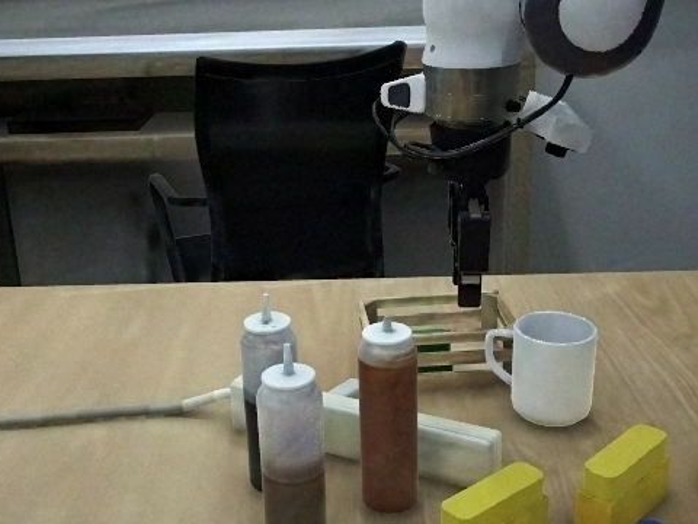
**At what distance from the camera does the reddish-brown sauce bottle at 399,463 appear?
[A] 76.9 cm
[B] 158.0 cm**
[A] 76.9 cm

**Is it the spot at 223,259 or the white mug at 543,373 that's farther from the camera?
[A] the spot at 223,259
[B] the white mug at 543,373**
[A] the spot at 223,259

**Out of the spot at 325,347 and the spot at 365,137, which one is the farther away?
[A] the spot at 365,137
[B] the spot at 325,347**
[A] the spot at 365,137

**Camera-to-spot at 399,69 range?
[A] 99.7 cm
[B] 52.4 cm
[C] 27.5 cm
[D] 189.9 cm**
[D] 189.9 cm

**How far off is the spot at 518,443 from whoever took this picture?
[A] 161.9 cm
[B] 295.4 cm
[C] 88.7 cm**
[C] 88.7 cm

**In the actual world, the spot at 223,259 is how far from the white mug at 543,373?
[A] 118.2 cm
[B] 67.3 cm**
[A] 118.2 cm

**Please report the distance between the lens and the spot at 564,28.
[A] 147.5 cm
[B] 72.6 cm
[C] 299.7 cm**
[B] 72.6 cm

